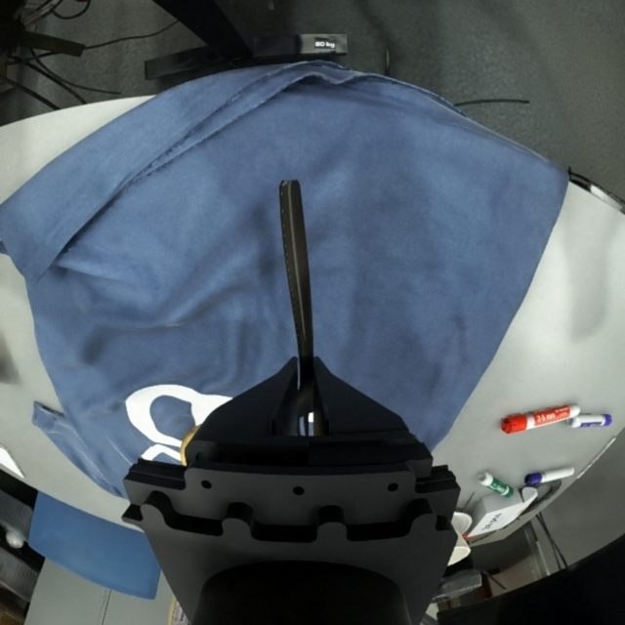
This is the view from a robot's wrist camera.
Between the white box located at 488,519 and point 89,321, what's the distance? Say it as you would aloud.
Answer: Six hundred eight millimetres
The white box located at 488,519 further away than point 411,489?
Answer: Yes
Tell me which of the black plastic fork located at 302,303 and the blue marker located at 583,420 sits nearer to the lens.
Answer: The black plastic fork
